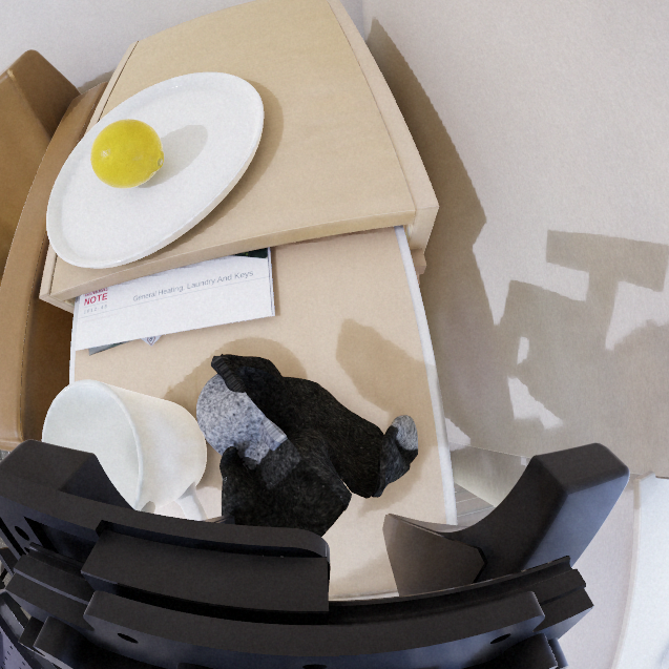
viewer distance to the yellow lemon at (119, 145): 8.2 in
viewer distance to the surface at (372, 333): 10.2 in
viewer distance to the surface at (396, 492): 8.9 in
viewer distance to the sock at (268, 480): 5.6 in
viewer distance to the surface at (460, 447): 24.3 in
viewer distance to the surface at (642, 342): 6.1 in
